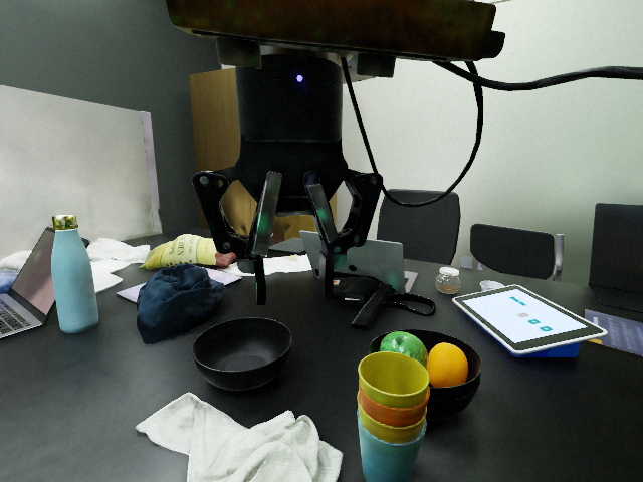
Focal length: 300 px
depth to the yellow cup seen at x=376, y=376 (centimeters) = 36.8
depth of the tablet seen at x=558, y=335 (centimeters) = 59.2
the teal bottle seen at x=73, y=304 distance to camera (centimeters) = 63.2
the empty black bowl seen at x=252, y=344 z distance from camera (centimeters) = 59.8
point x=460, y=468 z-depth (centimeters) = 37.2
